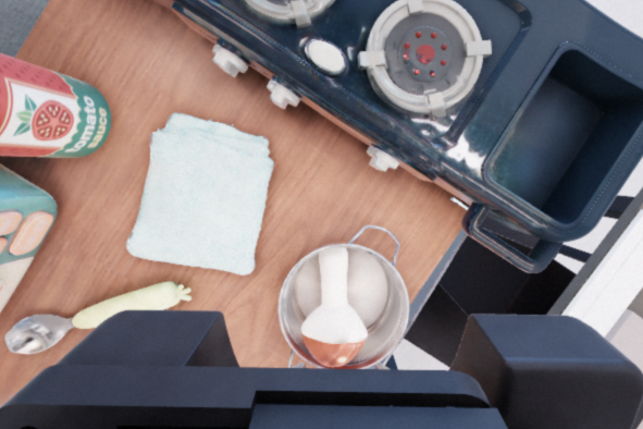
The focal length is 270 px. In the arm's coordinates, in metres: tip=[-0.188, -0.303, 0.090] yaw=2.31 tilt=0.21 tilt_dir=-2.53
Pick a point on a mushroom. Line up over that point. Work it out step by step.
Mushroom: at (335, 326)
Spot straight below the gripper: (337, 301)
Gap right in the image ≈ -0.002 m
Gap up in the image ≈ -0.011 m
Image right, in the arm's axes = (cos(yaw), sin(yaw)) = (cos(2.31), sin(2.31)) = (-0.674, 0.739)
Image up, in the arm's axes = (-sin(yaw), cos(yaw)) = (-0.739, -0.674)
Move = gap right × image right + gap up × image up = -0.002 × (-0.674, 0.739) + (-0.011) × (-0.739, -0.674) = (0.009, 0.006) m
New position = tip + move = (-0.188, -0.303) + (0.009, 0.006) = (-0.179, -0.297) m
Distance to move = √(0.009² + 0.006²) = 0.011 m
Lined up already (within 0.02 m)? 0.011 < 0.02, so yes
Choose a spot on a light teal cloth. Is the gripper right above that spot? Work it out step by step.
Light teal cloth: at (188, 155)
Spot straight below the gripper: (337, 301)
Gap right in the image ≈ -0.121 m
Gap up in the image ≈ 0.110 m
Image right, in the arm's axes = (cos(yaw), sin(yaw)) = (cos(2.31), sin(2.31)) = (-0.674, 0.739)
Image up, in the arm's axes = (-sin(yaw), cos(yaw)) = (-0.739, -0.674)
Move = gap right × image right + gap up × image up = -0.121 × (-0.674, 0.739) + 0.110 × (-0.739, -0.674) = (0.000, -0.164) m
New position = tip + move = (-0.188, -0.303) + (0.000, -0.164) = (-0.188, -0.467) m
Distance to move = √(0.000² + (-0.164)²) = 0.164 m
Lined up (within 0.02 m)? 0.164 ≥ 0.02, so no
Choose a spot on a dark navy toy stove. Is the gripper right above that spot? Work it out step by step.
Dark navy toy stove: at (460, 38)
Spot straight below the gripper: (337, 301)
Gap right in the image ≈ 0.082 m
Gap up in the image ≈ 0.191 m
Image right, in the arm's axes = (cos(yaw), sin(yaw)) = (cos(2.31), sin(2.31)) = (-0.674, 0.739)
Image up, in the arm's axes = (-sin(yaw), cos(yaw)) = (-0.739, -0.674)
Move = gap right × image right + gap up × image up = 0.082 × (-0.674, 0.739) + 0.191 × (-0.739, -0.674) = (-0.196, -0.068) m
New position = tip + move = (-0.188, -0.303) + (-0.196, -0.068) = (-0.384, -0.371) m
Distance to move = √((-0.196)² + (-0.068)²) = 0.207 m
Lined up (within 0.02 m)? 0.207 ≥ 0.02, so no
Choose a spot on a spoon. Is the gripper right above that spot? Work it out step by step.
Spoon: at (25, 333)
Spot straight below the gripper: (337, 301)
Gap right in the image ≈ -0.262 m
Gap up in the image ≈ -0.041 m
Image right, in the arm's axes = (cos(yaw), sin(yaw)) = (cos(2.31), sin(2.31)) = (-0.674, 0.739)
Image up, in the arm's axes = (-sin(yaw), cos(yaw)) = (-0.739, -0.674)
Move = gap right × image right + gap up × image up = -0.262 × (-0.674, 0.739) + (-0.041) × (-0.739, -0.674) = (0.207, -0.166) m
New position = tip + move = (-0.188, -0.303) + (0.207, -0.166) = (0.019, -0.469) m
Distance to move = √(0.207² + (-0.166)²) = 0.265 m
Lined up (within 0.02 m)? 0.265 ≥ 0.02, so no
